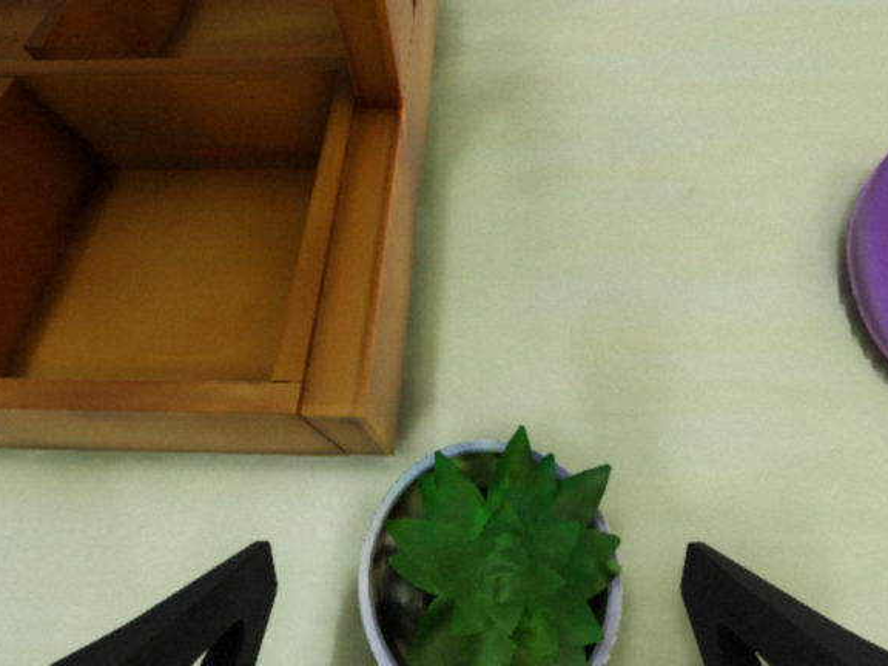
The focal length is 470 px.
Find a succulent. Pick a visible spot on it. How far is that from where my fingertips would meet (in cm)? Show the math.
Where the fingertips would meet: pixel (477, 564), depth ~ 10.3 cm
Succulent: pixel (531, 546), depth ~ 9.3 cm
Ahead = object depth - fingertip depth = 9.3 - 10.3 = -1.0 cm
Right of the fingertips ~ 1.0 cm
Down from the fingertips ~ -0.8 cm
Distance = sqrt(ahead**2 + right**2 + down**2) = sqrt((-1.0)**2 + 1.0**2 + (-0.8)**2) = 1.6 cm
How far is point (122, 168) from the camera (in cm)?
20.5
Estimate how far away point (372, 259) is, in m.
0.128
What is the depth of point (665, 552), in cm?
13.7
